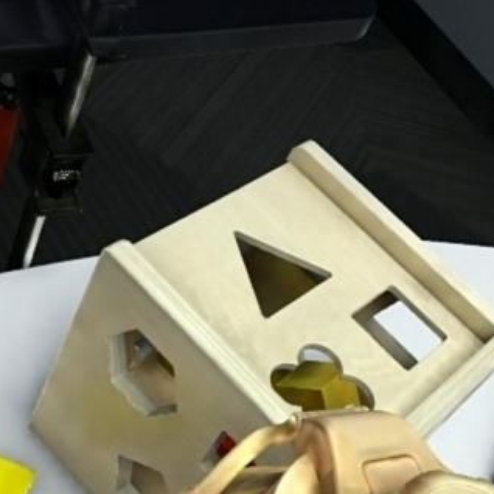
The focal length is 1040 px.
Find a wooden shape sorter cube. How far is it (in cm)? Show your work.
Location: (219, 266)
Endpoints: (54, 456), (436, 253)
Size in pixels = sqrt((436 - 54)**2 + (456 - 253)**2) = 433 px
True size ~ 20.3 cm
Depth = focal length * true size / size in pixels = 1040 * 20.3 / 433 = 48.8 cm
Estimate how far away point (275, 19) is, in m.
0.551
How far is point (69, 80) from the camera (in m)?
0.491
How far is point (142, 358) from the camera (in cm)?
53.5
